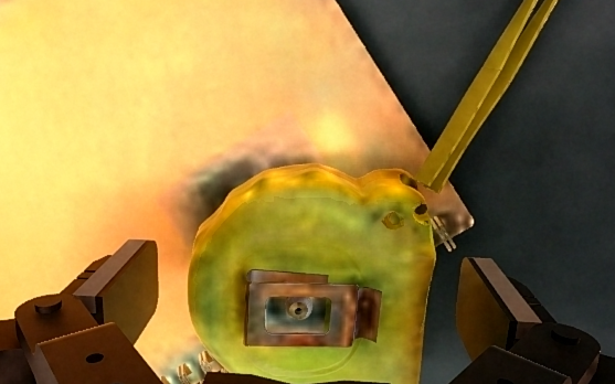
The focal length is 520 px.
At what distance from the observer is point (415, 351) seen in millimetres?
140

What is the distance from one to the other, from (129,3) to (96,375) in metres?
0.114

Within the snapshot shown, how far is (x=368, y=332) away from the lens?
0.449ft

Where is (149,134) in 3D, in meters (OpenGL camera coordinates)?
(-0.049, 0.018, -0.162)

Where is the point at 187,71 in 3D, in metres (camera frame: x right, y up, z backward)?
(-0.036, 0.037, -0.156)

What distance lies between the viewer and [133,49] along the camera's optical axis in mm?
155

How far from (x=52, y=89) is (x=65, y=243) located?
1.99 inches

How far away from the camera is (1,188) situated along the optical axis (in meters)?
0.168

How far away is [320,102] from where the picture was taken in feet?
0.518

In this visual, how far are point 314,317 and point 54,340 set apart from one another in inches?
2.75

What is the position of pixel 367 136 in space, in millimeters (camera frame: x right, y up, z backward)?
(18, 17, -160)

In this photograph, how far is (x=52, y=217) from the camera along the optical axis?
0.559 feet

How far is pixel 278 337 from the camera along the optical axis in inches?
5.25

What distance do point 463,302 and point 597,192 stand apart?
6.9 cm

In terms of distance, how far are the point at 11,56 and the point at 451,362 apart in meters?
0.180

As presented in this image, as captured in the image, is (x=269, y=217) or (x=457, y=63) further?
(x=457, y=63)

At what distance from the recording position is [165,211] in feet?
0.554

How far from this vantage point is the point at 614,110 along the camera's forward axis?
0.166m

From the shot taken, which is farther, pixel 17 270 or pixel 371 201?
pixel 17 270

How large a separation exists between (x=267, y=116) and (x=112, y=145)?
5.0 centimetres

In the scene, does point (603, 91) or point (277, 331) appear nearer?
point (277, 331)
